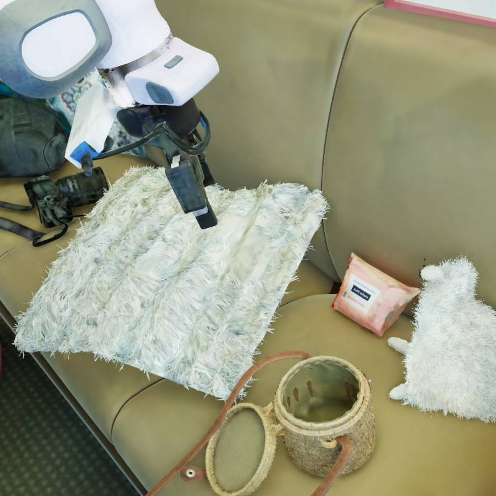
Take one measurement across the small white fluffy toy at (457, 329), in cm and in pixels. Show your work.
Actual span ≈ 22.8 cm
Endpoints: (457, 258), (457, 414)
Span in the image = 414 - 258 = 156 px
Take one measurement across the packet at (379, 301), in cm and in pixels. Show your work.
Actual span ≈ 11.3 cm
Endpoints: (342, 281), (401, 313)
Span in the image = √((401 - 342)² + (313 - 281)²) = 67 px
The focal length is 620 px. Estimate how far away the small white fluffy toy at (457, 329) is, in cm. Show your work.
Distance = focal length × actual span / span in the image = 620 × 22.8 / 156 = 90.6 cm
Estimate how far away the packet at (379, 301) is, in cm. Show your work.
Distance = focal length × actual span / span in the image = 620 × 11.3 / 67 = 104.6 cm
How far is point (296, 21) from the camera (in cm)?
104.9
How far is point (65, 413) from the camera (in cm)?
163.0
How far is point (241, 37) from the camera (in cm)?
115.0
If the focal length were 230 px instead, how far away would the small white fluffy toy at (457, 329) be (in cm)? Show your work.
Distance = focal length × actual span / span in the image = 230 × 22.8 / 156 = 33.6 cm
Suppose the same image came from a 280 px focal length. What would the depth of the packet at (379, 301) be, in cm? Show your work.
Distance = focal length × actual span / span in the image = 280 × 11.3 / 67 = 47.2 cm
